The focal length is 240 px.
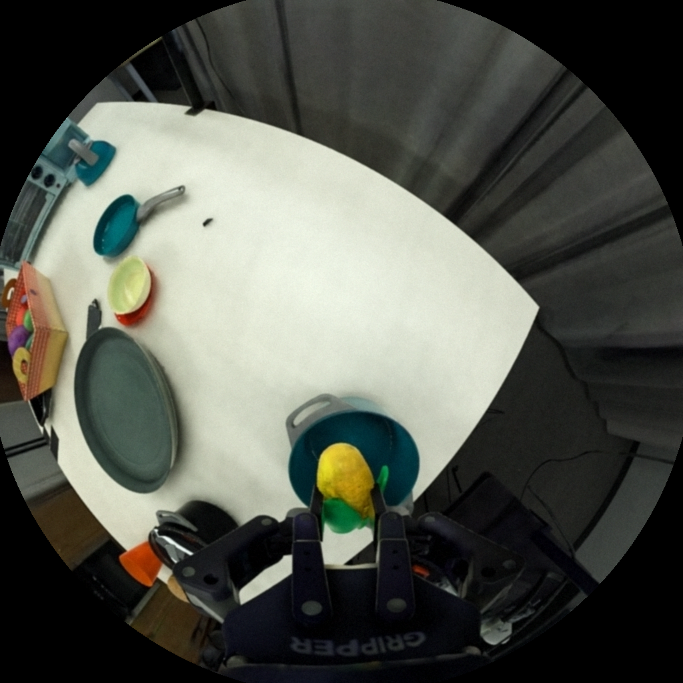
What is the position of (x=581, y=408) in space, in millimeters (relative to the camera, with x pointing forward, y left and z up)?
(1047, -1647, -459)

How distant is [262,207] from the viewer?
27.3 cm

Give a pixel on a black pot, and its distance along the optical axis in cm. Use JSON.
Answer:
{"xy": [202, 518], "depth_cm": 21.8}

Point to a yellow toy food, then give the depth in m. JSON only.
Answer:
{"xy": [341, 467], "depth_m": 0.121}

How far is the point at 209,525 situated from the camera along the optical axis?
21.3cm

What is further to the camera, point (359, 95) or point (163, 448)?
point (359, 95)

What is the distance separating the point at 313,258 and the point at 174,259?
20.0 cm

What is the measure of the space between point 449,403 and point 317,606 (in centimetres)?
26.5

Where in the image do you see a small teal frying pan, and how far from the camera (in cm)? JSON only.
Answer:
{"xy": [119, 226], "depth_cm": 26.7}

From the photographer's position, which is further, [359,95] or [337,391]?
[359,95]

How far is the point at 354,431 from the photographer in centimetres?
26.4

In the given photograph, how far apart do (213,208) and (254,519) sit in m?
0.354

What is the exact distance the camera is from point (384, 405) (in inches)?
10.54

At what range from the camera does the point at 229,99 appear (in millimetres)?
800

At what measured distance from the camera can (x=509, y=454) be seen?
1031 millimetres

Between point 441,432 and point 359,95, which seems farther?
point 359,95

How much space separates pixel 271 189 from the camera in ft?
0.898

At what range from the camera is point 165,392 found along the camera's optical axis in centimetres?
24.1

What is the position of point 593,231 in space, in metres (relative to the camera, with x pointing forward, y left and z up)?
(0.406, -0.778, 0.341)

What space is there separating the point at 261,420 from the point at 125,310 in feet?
0.815

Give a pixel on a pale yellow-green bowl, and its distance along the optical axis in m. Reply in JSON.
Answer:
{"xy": [125, 289], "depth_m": 0.255}

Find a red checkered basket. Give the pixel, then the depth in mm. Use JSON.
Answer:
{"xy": [65, 335], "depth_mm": 253}
